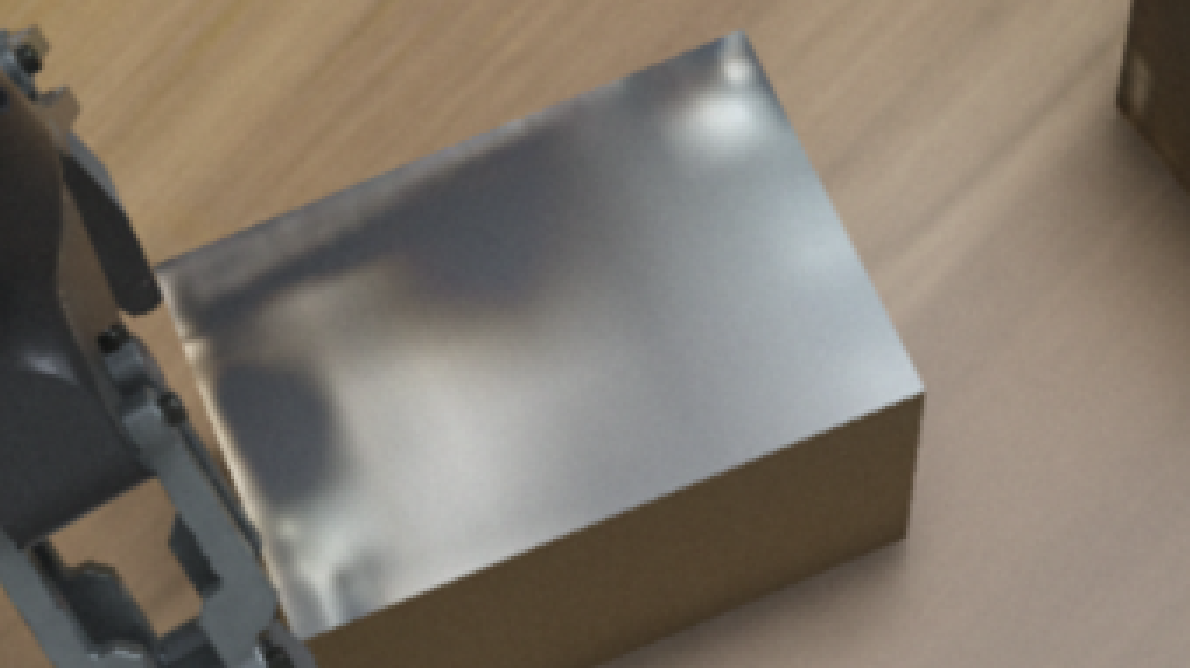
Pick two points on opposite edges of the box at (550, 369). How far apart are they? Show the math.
True size ≈ 12.8 cm
Endpoints: (460, 143), (659, 639)
Size in pixels = √((659 − 460)² + (639 − 143)²) = 534 px
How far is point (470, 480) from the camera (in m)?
0.626
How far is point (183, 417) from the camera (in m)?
0.462
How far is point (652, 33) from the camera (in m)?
0.775
